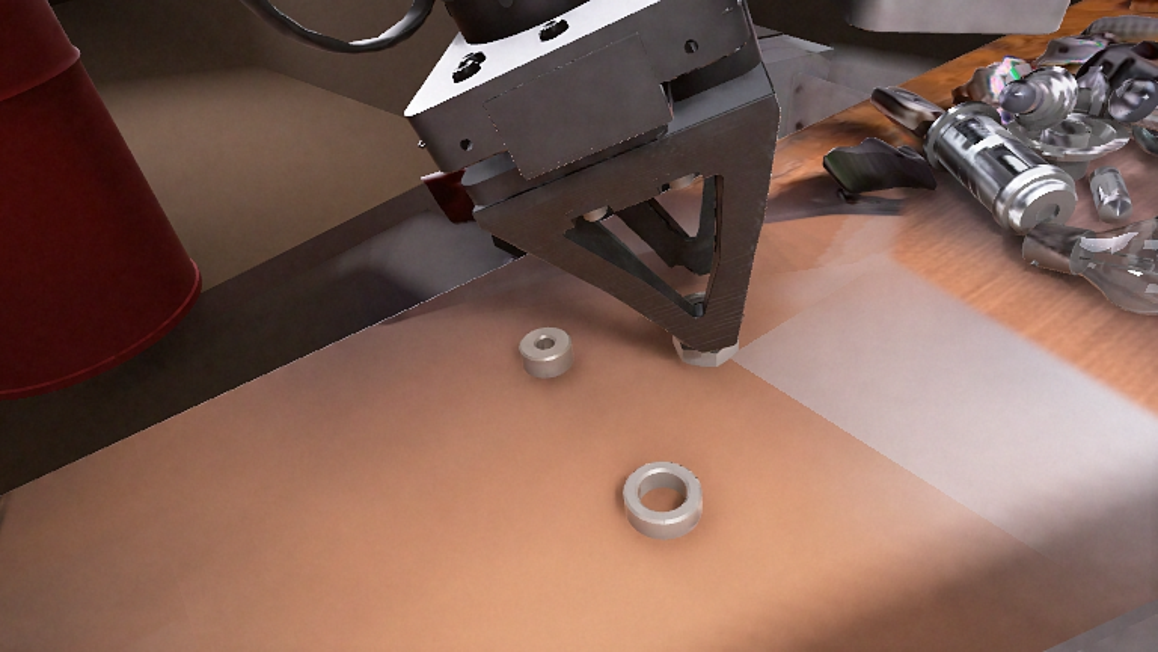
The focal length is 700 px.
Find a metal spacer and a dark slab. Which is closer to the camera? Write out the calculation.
Metal spacer: pixel (643, 516), depth: about 16.8 cm
Dark slab: pixel (908, 171), depth: about 27.9 cm
Comparison: 16.8 < 27.9
Closer to the camera: metal spacer
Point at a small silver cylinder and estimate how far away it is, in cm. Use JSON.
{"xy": [1104, 195], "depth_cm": 25.6}
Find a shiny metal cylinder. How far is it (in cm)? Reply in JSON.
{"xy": [1010, 189], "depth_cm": 24.5}
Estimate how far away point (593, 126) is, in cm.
12.9
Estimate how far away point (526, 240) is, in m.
0.161
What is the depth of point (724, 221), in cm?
16.2
